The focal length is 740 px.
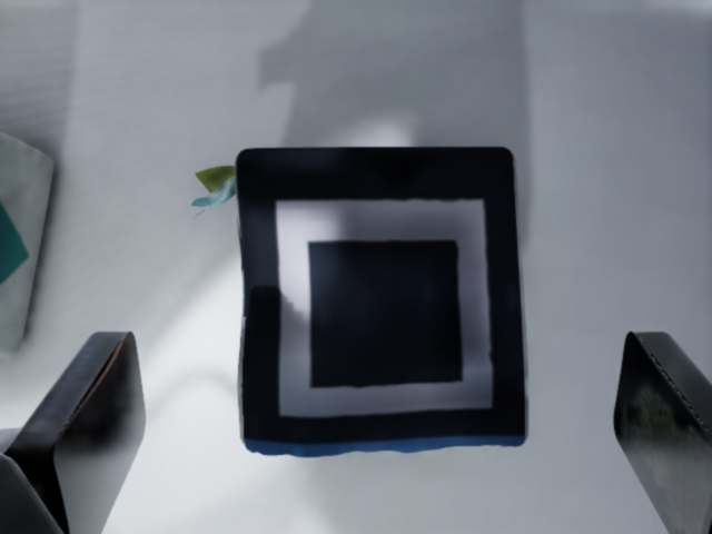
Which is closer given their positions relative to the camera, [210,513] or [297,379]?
[297,379]

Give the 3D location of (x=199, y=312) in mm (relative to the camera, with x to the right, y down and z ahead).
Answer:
(-58, 17, 272)

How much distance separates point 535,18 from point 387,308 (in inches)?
5.61

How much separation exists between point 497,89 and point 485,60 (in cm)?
1.2

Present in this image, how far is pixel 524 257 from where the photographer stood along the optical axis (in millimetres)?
269

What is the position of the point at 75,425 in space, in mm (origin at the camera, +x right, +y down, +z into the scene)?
(-39, 22, 101)

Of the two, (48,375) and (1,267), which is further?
(48,375)

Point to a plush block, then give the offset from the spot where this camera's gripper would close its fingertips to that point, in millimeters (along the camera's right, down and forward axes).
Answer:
(418, 350), offset (12, 8, 46)

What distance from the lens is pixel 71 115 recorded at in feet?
0.899

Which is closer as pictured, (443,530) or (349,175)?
(349,175)

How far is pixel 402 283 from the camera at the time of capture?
189 millimetres

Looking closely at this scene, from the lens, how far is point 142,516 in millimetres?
272

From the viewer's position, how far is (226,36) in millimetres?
273

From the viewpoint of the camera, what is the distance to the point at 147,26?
274 millimetres

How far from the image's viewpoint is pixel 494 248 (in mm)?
190

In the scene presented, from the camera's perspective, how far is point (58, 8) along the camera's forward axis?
0.275m

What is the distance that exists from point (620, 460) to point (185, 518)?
0.160 meters

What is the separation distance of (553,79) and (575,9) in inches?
1.06
